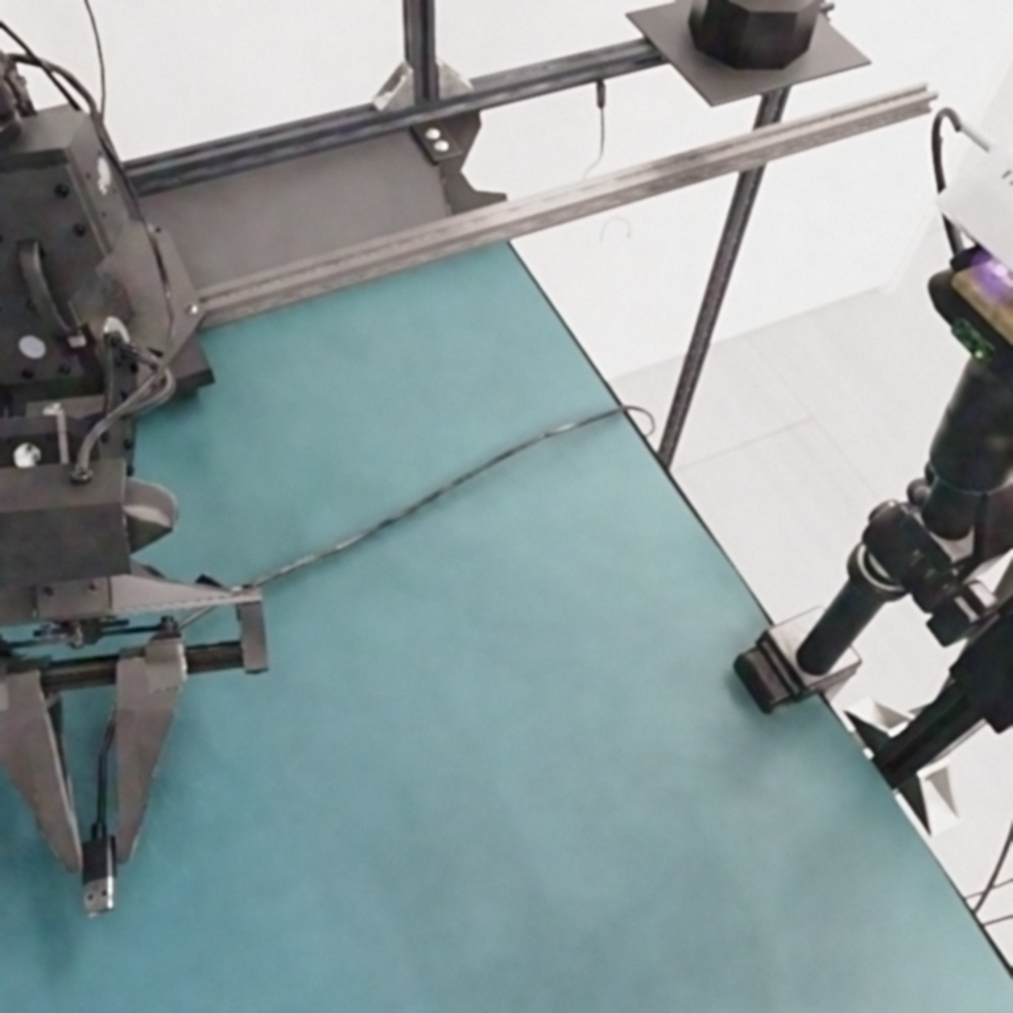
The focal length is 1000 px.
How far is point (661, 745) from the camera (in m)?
0.51
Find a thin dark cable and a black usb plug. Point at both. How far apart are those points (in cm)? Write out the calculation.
Thin dark cable: at (598, 417), depth ≈ 61.3 cm
Black usb plug: at (102, 872), depth ≈ 42.5 cm
Offset across the image ≈ 31.1 cm
Depth offset = 61.3 - 42.5 = 18.8 cm
Total distance = √(offset across the image² + depth offset²) = √(31.1² + 18.8²) = 36.3 cm
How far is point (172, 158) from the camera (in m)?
0.73
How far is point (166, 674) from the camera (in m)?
0.42
